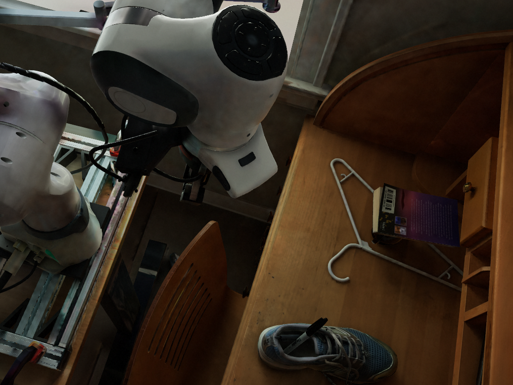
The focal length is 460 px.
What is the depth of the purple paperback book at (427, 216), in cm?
90.4
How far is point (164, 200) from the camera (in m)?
1.91
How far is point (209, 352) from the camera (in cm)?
126.8
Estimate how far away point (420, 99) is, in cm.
99.9
